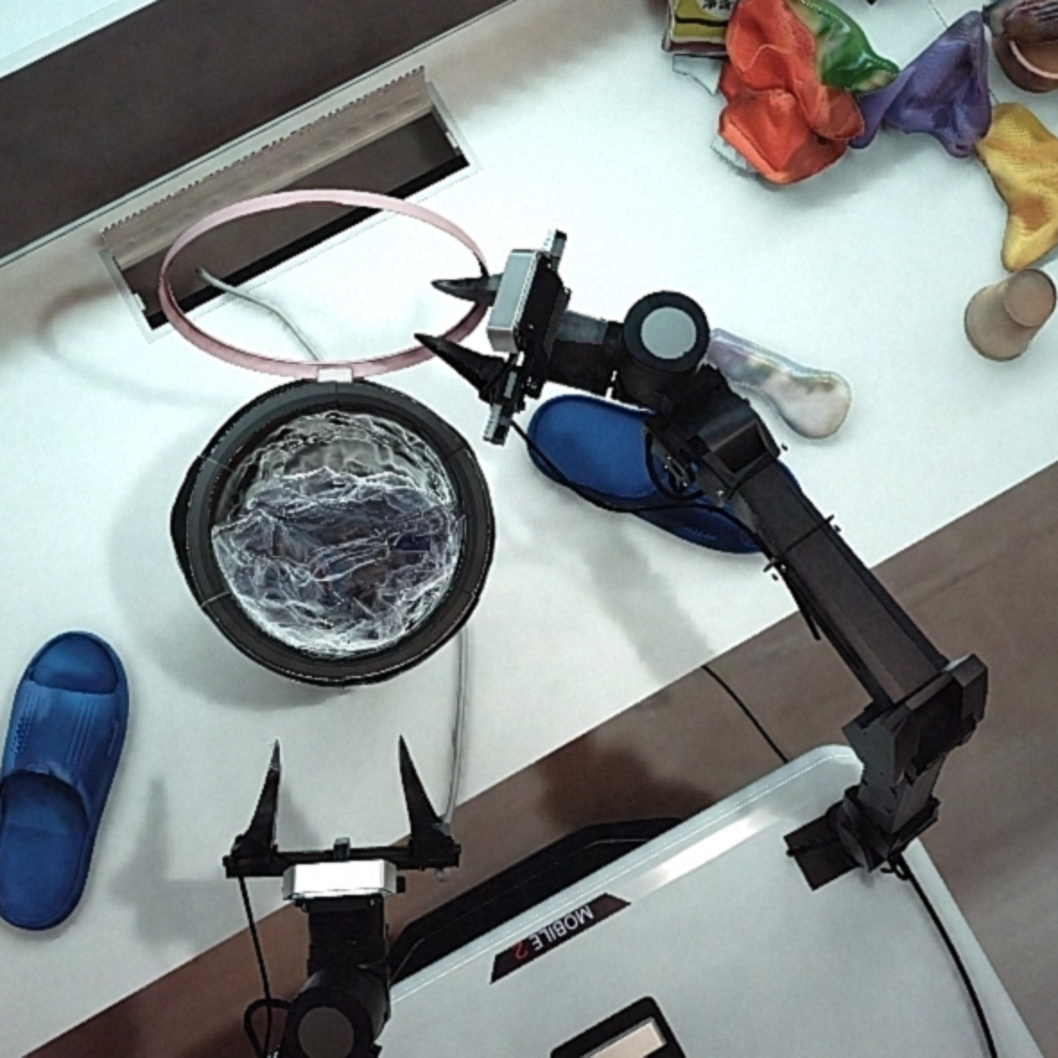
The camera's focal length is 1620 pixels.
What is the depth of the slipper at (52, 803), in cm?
147.7
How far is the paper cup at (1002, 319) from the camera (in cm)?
163.5
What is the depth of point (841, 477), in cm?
159.6
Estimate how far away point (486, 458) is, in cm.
159.7
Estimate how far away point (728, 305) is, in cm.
163.1
